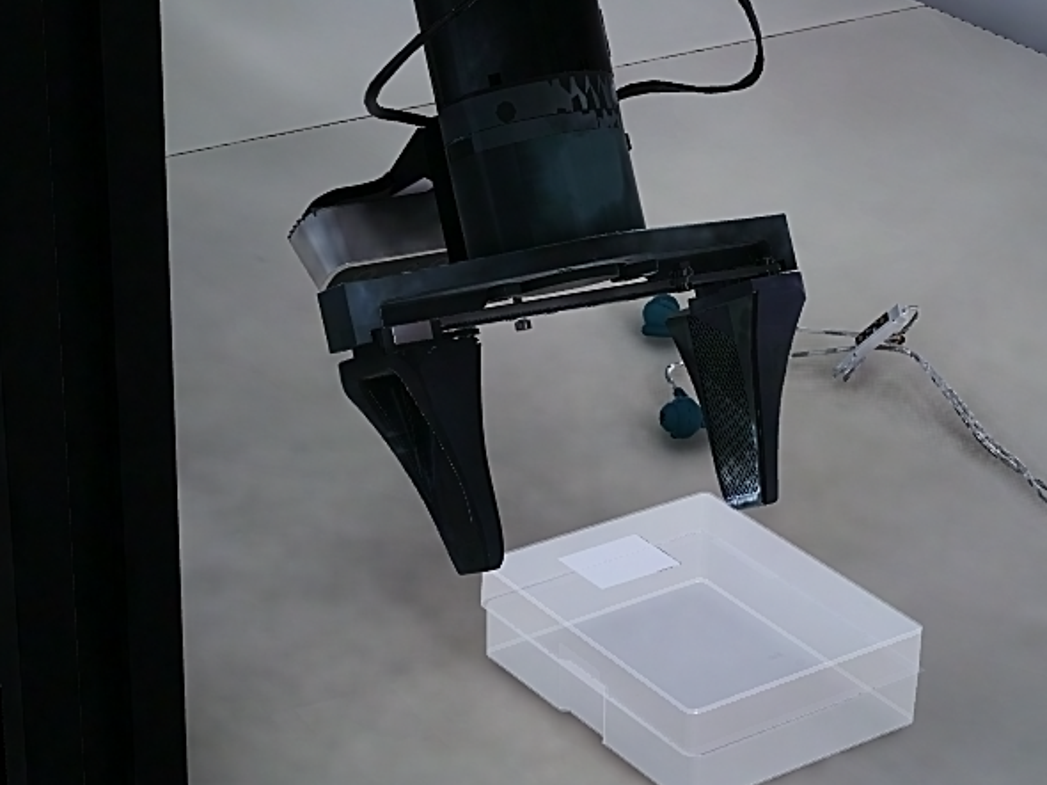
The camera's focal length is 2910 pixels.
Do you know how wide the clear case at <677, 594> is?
0.121 meters.
